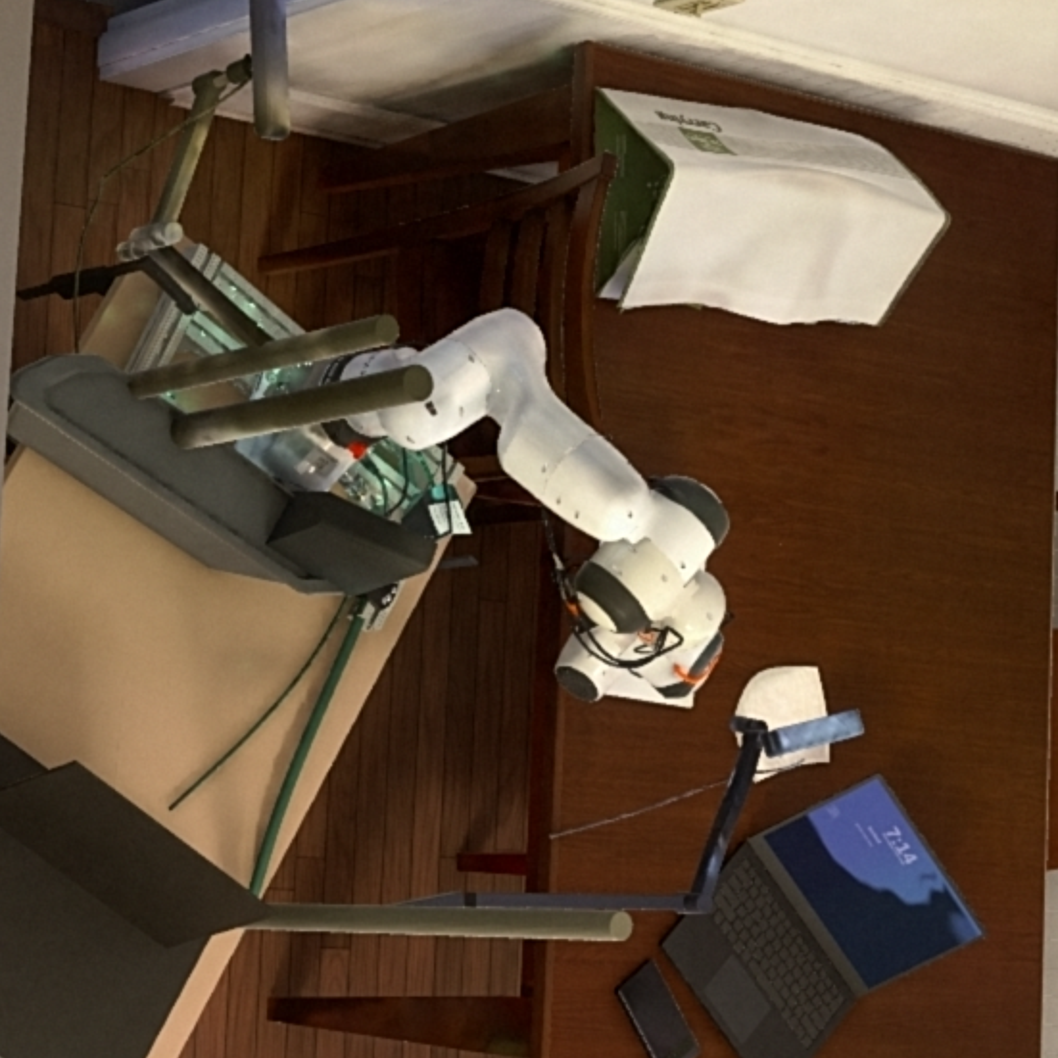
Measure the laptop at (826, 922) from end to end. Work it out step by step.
Real span ≈ 41.1 cm
Endpoints: (704, 1011), (930, 848)
Span in the image = √((930 − 704)² + (1011 − 848)²) = 279 px
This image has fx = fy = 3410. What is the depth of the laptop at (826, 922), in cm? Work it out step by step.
Distance = focal length × real span / span in the image = 3410 × 41.1 / 279 = 502.3 cm
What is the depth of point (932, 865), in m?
5.013
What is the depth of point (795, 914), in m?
5.062
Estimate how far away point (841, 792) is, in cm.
497.1
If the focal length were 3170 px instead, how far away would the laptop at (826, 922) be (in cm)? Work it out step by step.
Distance = focal length × real span / span in the image = 3170 × 41.1 / 279 = 467.0 cm
